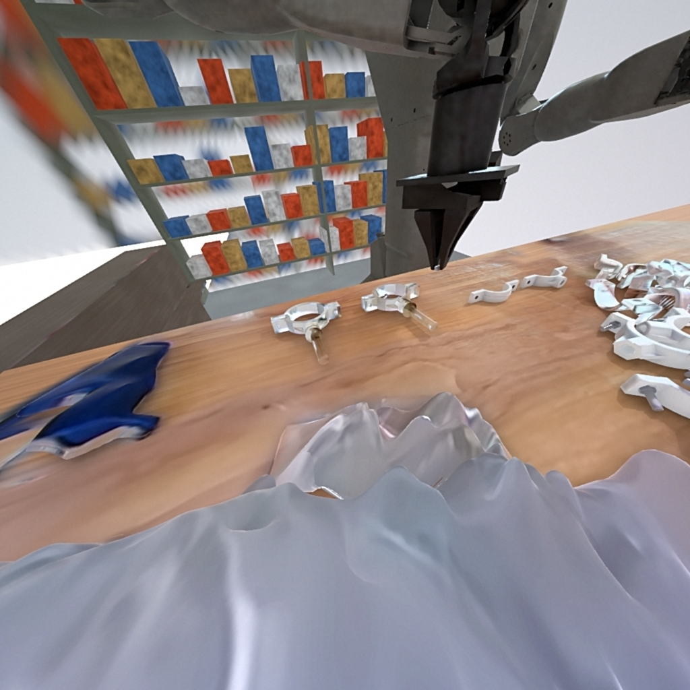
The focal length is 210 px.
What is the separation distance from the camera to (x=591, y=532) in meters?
0.099

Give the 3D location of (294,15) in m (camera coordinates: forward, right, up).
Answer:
(0.178, -0.043, 0.280)

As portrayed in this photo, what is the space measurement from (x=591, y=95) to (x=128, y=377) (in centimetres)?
102.3

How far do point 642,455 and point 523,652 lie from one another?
0.454 ft

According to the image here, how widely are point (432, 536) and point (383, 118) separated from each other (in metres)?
0.859

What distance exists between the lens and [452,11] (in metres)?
0.153

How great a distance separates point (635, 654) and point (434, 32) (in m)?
0.360

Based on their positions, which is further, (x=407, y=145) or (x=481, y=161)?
(x=407, y=145)

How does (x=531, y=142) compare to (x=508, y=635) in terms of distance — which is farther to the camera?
(x=531, y=142)

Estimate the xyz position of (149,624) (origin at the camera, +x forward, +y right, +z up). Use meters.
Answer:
(0.061, -0.057, -0.082)

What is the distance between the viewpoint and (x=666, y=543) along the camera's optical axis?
0.322 ft

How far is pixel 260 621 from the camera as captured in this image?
53 mm

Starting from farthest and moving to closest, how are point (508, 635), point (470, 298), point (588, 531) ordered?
point (470, 298)
point (588, 531)
point (508, 635)

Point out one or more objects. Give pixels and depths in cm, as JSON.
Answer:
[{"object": "white metal clamp", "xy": [315, 327], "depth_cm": 26.0}, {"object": "white plastic clamp", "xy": [478, 296], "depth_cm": 30.7}]

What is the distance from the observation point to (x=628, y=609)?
0.251 feet

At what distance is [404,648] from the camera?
0.050 metres

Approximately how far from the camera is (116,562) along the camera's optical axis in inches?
3.12

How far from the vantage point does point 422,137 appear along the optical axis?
19.09 inches
